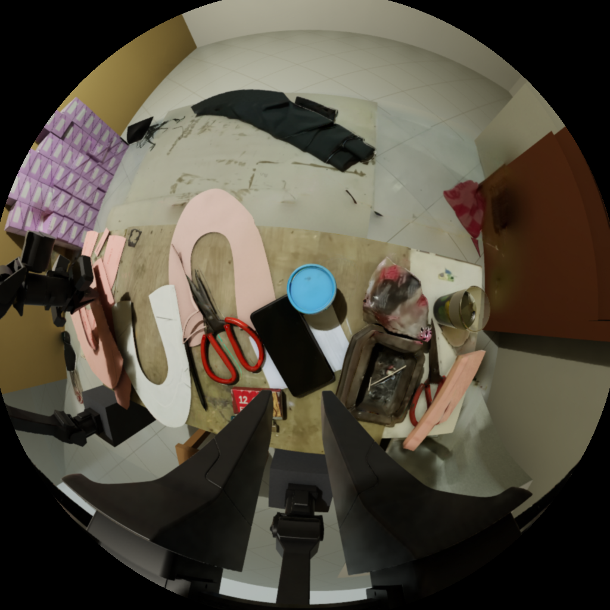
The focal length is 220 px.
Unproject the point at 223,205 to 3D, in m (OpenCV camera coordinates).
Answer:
(-0.155, -0.190, 0.366)

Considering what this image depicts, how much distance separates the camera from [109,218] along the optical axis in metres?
1.030

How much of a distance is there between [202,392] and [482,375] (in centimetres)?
136.1

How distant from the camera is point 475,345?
343mm

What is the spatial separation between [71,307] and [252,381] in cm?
42.9

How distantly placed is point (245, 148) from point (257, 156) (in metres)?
0.120

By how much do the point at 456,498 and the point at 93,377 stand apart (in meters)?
1.944

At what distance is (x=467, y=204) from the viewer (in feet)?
3.072

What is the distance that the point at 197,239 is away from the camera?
14.36 inches

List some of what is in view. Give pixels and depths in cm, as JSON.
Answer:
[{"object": "clear snack bag", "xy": [388, 286], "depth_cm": 31.0}, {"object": "black smartphone", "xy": [285, 333], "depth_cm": 34.8}, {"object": "pink foam strip", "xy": [460, 383], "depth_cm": 31.7}, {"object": "black folded fabric", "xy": [270, 111], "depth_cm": 92.8}]

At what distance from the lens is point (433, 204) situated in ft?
3.133

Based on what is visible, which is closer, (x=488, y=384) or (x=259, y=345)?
(x=259, y=345)

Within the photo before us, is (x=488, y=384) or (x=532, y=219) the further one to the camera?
(x=488, y=384)

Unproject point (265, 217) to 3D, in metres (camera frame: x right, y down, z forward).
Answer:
(-0.191, -0.424, 0.982)

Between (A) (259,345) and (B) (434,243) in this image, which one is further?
(B) (434,243)

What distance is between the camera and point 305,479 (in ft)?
1.142

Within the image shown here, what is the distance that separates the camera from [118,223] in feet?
3.354

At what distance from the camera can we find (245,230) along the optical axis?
14.25 inches
